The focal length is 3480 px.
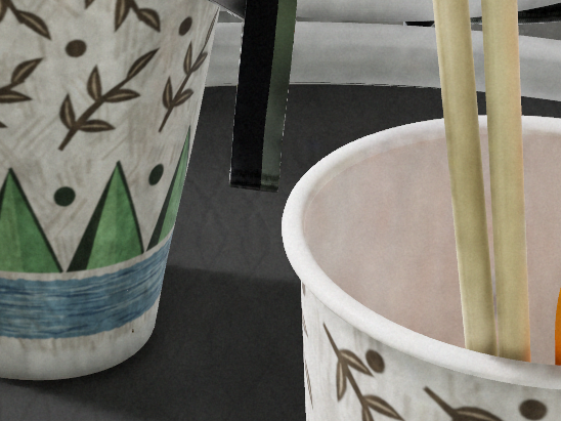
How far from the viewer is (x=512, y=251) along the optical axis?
508 millimetres

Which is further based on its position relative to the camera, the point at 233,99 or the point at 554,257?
the point at 233,99

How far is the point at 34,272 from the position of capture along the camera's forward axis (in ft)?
2.357

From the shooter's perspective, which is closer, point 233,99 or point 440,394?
point 440,394

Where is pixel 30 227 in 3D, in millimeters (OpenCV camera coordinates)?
(-51, 4, 710)

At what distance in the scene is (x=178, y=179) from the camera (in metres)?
0.730

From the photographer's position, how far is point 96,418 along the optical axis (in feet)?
2.382

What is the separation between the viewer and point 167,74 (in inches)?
27.68

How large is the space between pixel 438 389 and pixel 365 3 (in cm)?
34.2

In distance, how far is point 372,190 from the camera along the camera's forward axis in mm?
600

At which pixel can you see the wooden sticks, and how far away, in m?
[463,209], 0.502 m

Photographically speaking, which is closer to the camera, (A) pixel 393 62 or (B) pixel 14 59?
(B) pixel 14 59

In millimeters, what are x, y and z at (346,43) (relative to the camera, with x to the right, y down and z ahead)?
(16, -42, 866)

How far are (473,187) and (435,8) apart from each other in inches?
1.74

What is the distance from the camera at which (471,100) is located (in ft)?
1.570

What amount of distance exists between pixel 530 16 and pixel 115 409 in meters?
0.210

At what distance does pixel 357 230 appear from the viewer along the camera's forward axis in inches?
23.61

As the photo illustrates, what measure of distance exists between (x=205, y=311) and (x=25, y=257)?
0.065m
